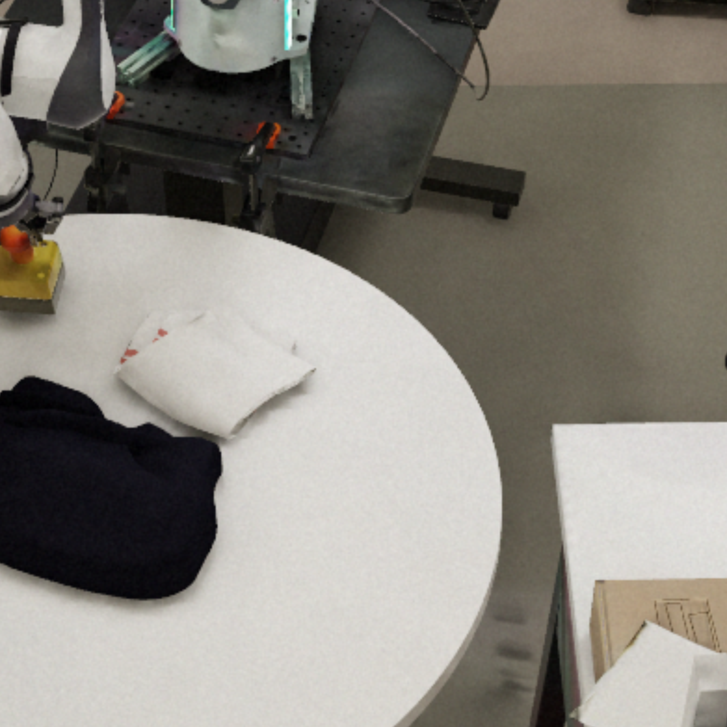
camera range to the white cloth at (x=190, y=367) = 2.3 m
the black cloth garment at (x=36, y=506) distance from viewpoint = 2.2 m
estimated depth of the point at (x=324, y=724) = 2.1 m
